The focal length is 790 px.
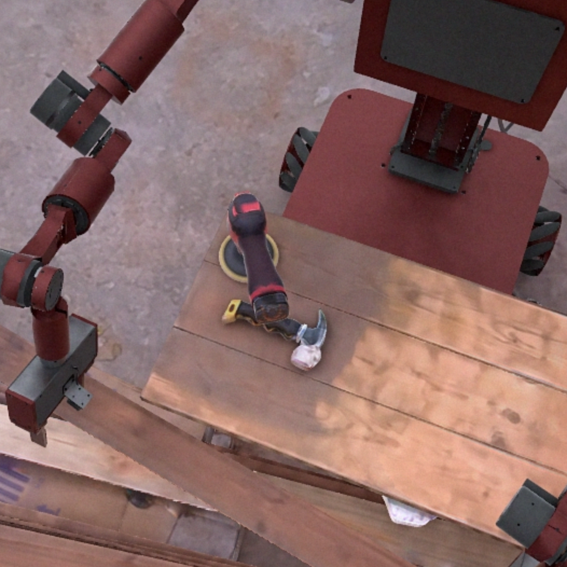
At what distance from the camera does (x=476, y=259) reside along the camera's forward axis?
1.761m

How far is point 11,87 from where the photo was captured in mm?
2334

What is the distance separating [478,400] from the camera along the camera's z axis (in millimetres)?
1215

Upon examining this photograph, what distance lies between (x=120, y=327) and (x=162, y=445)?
0.868 meters

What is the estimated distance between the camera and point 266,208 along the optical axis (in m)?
2.185

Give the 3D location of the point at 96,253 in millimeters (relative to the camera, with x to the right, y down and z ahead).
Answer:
(-506, -80, 2121)

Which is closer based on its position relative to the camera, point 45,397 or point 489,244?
point 45,397

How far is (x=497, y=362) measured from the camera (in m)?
1.240

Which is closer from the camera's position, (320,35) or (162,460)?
(162,460)

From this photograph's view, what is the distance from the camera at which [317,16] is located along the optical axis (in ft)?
8.066

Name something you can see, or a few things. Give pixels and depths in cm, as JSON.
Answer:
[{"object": "reddish-brown plank", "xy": [1, 387], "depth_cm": 140.4}, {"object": "long brown plank", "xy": [320, 533], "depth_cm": 116.8}, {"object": "dark brown planks", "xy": [340, 489], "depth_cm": 134.0}]

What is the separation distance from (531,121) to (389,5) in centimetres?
28.2

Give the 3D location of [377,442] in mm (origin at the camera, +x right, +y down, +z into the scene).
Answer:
(143, 240, 1186)

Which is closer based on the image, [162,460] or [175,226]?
[162,460]

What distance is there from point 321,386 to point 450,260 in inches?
25.87

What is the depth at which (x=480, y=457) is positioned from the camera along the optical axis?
46.45 inches

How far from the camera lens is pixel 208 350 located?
1241mm

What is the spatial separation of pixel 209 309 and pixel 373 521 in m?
0.447
